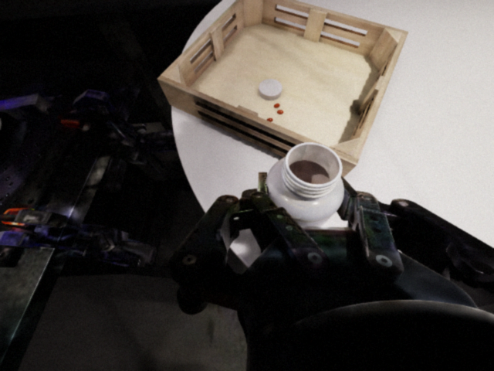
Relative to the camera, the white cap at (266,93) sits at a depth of 320 mm.
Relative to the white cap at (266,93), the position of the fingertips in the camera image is lower.
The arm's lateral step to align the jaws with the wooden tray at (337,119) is 94 mm right.
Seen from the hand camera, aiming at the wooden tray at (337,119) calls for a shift up.
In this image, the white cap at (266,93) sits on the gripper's left.
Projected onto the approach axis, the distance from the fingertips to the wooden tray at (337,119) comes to 176 mm.
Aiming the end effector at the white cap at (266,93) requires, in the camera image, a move up.
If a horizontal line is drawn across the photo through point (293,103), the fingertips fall below it.
